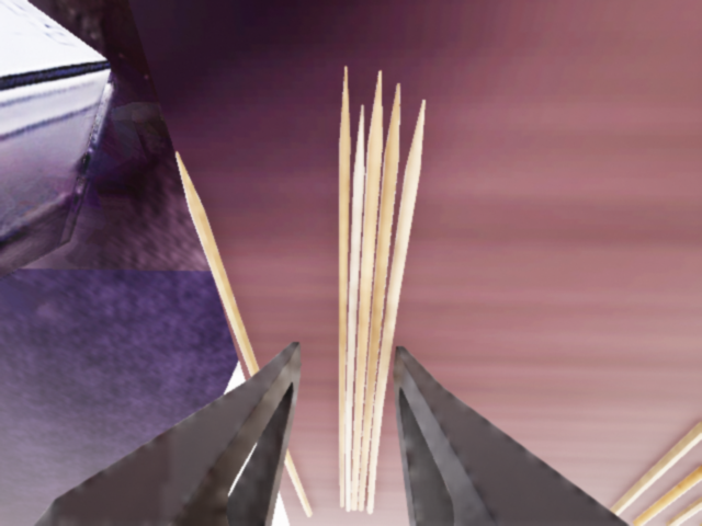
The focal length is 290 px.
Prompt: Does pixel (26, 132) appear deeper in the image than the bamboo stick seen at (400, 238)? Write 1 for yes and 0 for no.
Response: 1

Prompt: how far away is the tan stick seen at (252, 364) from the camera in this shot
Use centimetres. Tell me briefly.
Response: The tan stick seen at (252, 364) sits 11.8cm from the camera.

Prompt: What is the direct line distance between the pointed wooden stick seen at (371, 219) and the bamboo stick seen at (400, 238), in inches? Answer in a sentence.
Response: distance from the pointed wooden stick seen at (371, 219) to the bamboo stick seen at (400, 238) is roughly 0.4in

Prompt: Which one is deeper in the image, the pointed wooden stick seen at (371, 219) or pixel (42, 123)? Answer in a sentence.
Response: Between pixel (42, 123) and the pointed wooden stick seen at (371, 219), the one lying at greater depth is pixel (42, 123).

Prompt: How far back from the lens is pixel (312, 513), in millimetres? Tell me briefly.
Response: The distance from the camera to pixel (312, 513) is 199mm.

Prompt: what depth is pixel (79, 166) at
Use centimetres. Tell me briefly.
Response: Along the camera's viewing axis, pixel (79, 166) is 36.3cm out.

